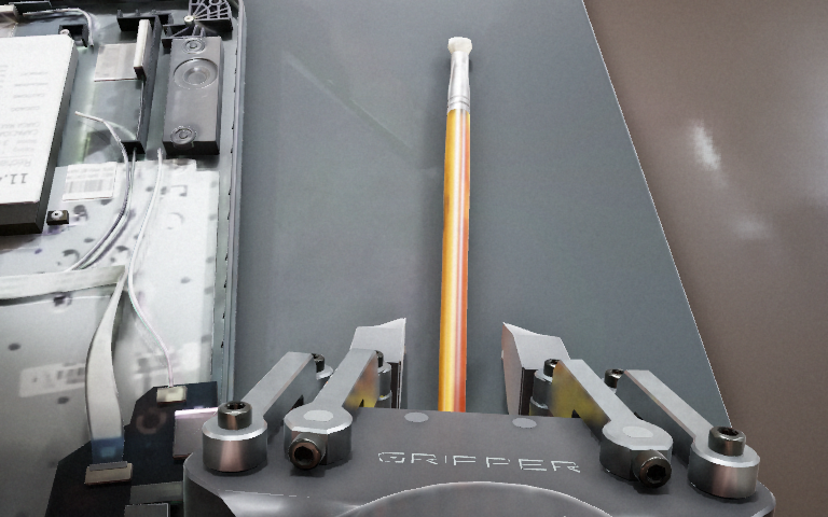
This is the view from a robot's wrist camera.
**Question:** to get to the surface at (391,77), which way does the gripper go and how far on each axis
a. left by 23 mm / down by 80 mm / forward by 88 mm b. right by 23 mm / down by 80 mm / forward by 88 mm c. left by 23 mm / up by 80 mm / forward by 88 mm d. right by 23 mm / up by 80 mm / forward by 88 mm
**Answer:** c. left by 23 mm / up by 80 mm / forward by 88 mm

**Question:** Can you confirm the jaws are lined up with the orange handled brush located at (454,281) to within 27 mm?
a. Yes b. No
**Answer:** a. Yes

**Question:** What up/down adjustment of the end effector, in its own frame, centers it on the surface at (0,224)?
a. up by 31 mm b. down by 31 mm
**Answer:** a. up by 31 mm

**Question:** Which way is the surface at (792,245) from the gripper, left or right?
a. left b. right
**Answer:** b. right

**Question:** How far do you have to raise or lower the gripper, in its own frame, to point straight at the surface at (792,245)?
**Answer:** up by 20 mm

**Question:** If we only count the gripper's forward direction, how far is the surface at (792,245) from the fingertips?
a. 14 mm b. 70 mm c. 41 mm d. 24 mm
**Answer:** c. 41 mm

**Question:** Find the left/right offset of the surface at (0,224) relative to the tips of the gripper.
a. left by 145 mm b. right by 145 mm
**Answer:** a. left by 145 mm

